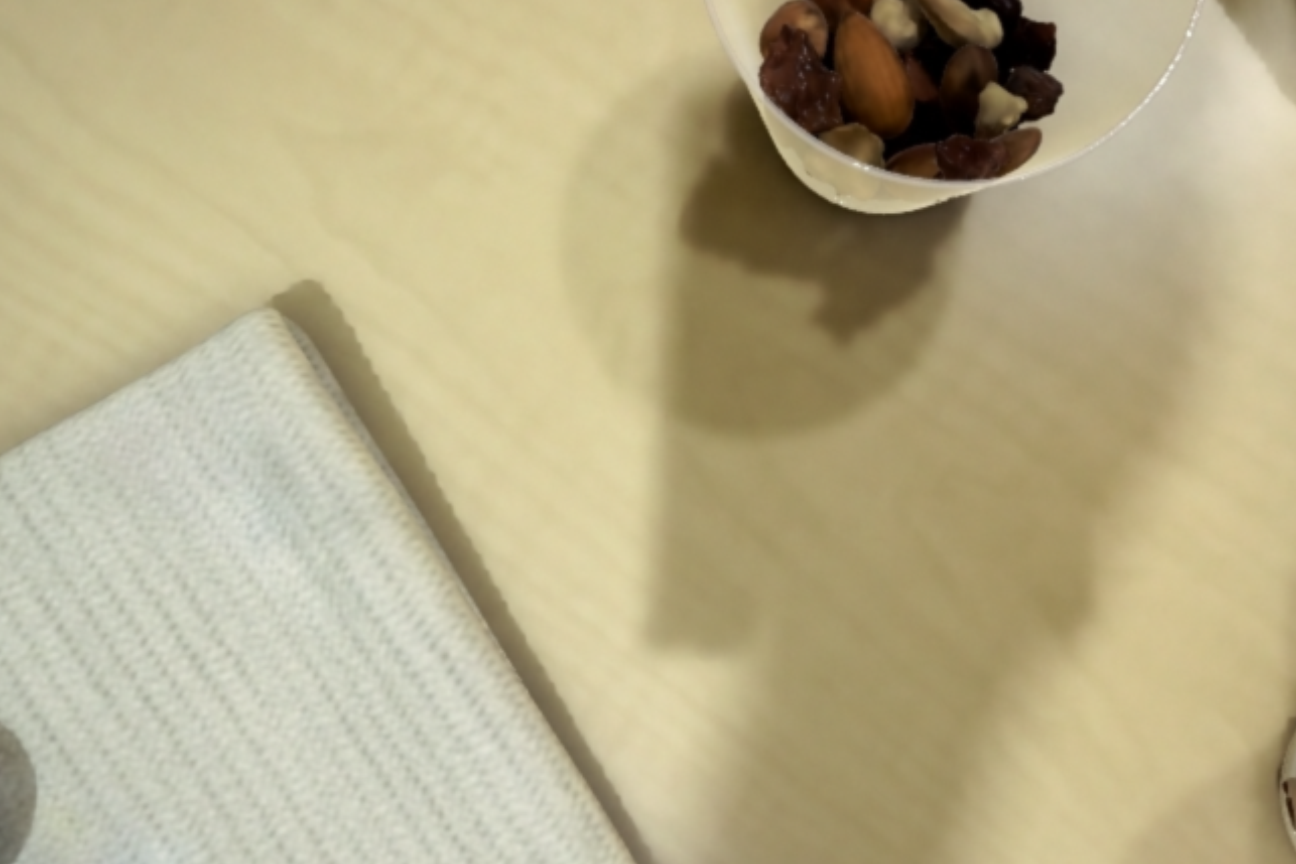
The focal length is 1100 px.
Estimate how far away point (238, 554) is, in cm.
23.3
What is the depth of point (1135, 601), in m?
0.251
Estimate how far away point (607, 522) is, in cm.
24.9
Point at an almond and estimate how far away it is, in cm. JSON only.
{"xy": [873, 99], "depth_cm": 22.1}
